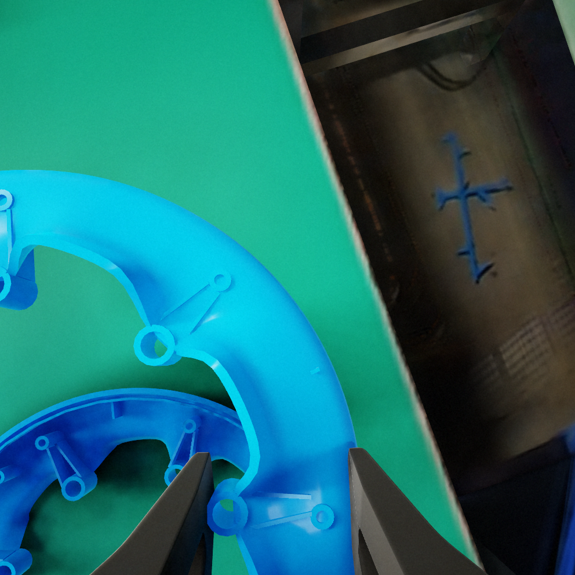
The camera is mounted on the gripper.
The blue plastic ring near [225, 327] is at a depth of 0.11 meters.
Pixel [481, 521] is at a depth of 0.79 meters.
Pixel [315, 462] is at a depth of 0.10 meters.
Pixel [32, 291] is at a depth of 0.11 meters.
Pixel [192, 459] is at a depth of 0.10 meters.
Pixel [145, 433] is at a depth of 0.19 meters.
